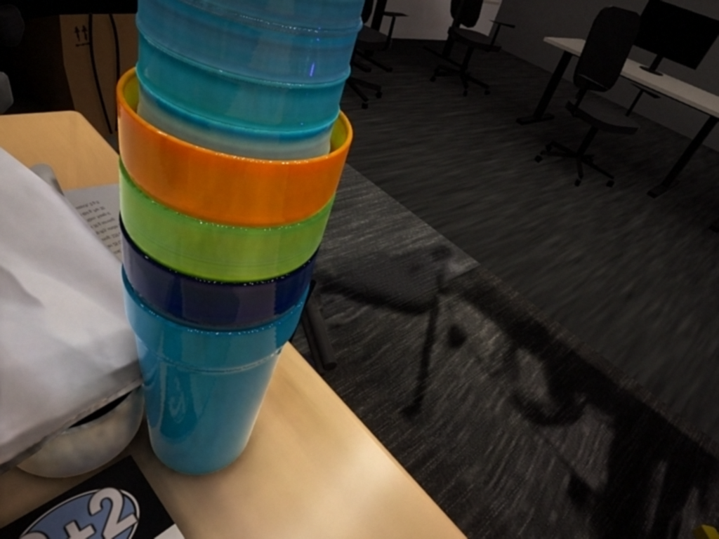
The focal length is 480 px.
**Camera-to-surface at [106, 295] range (centimetres)? Number only.**
28.0

**For this image, determine the depth of the green plastic tumbler at [175, 242]. Give it in centimetres. Number only.**
17.6

**Which is nearest the camera out of the surface at [422, 443] and the light blue cup at [269, 98]?**
light blue cup at [269, 98]

**How far into the scene is the orange plastic tumbler at [262, 184], counting from the camera (centimetres)? Number only.**
16.3

**I need to know which of the surface at [348, 354] and the blue plastic tumbler at [232, 368] is farther from the camera.**
surface at [348, 354]

